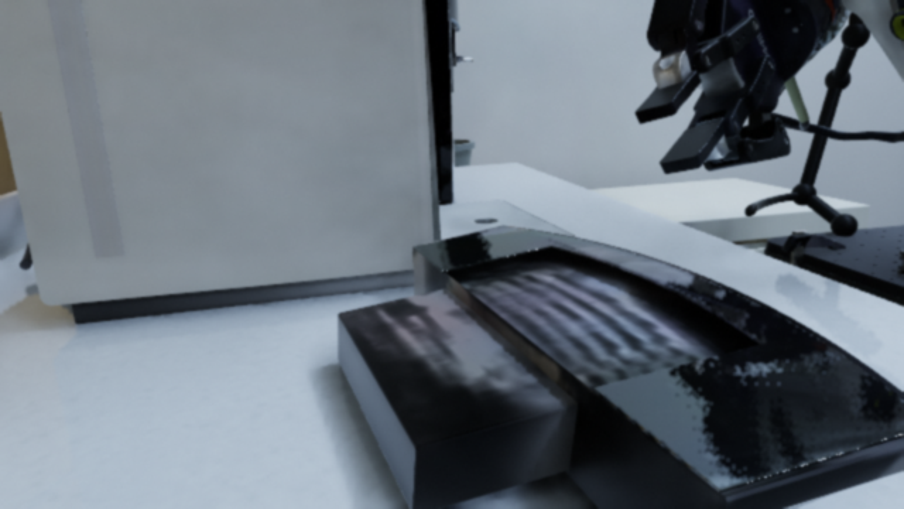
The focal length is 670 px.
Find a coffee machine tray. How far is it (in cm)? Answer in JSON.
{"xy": [694, 420], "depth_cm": 18.0}
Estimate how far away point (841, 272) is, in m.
0.85
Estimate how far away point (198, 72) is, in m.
0.39
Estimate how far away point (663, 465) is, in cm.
17.1
